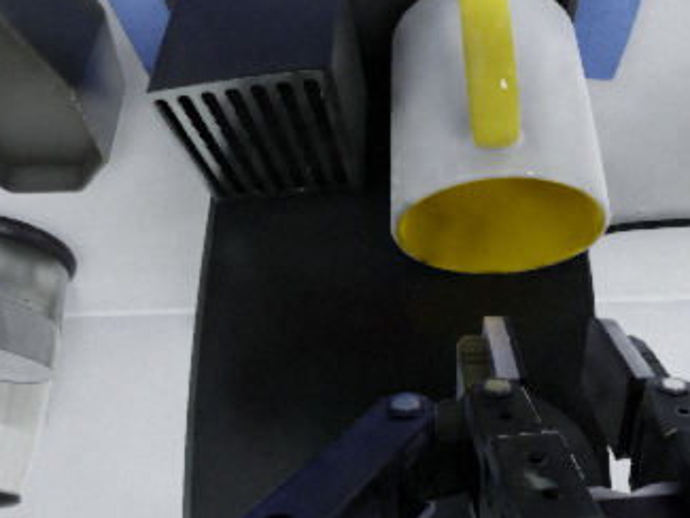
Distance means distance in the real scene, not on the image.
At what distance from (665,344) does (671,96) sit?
0.367 m

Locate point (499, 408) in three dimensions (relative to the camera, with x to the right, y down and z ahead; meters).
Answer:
(0.028, 0.028, 0.109)

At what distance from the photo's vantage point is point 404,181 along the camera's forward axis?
214mm

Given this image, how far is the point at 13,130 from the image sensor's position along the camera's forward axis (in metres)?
0.298

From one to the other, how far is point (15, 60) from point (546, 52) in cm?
22.9

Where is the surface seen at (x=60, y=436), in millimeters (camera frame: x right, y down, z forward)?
(-336, 197, 651)

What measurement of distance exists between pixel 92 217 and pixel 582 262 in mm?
388

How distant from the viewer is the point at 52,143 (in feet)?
1.029

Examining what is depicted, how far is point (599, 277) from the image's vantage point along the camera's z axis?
0.572 meters

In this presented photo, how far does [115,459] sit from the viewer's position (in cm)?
63.1

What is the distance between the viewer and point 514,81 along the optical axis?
0.565 ft

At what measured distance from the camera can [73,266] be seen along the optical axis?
55.1 centimetres

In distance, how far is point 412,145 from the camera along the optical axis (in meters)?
0.215

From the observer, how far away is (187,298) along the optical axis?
2.153 ft

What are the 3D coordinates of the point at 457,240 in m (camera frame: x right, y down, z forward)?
(0.048, -0.008, 0.263)

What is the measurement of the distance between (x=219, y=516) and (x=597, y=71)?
0.284 m

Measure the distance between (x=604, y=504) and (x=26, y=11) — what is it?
260 mm
